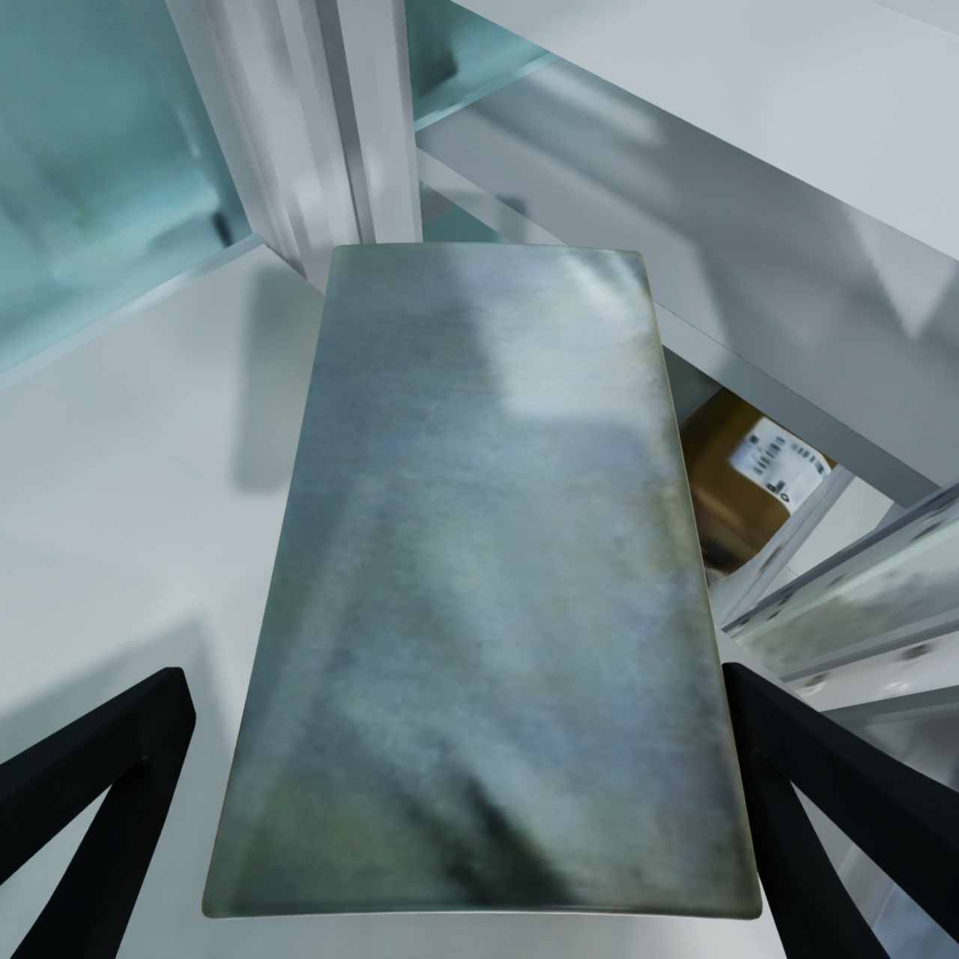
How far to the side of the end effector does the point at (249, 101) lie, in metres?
left: 0.090 metres
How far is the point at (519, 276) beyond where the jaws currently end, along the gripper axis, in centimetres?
7.4 centimetres
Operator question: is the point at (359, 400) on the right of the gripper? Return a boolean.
false
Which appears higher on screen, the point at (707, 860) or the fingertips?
the fingertips
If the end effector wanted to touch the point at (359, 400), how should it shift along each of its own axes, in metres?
left: 0.022 metres, up: 0.043 metres and forward: 0.044 metres
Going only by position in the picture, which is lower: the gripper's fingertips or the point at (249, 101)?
the gripper's fingertips
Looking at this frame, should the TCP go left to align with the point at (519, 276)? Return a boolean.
false
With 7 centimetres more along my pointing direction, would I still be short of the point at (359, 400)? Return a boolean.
false
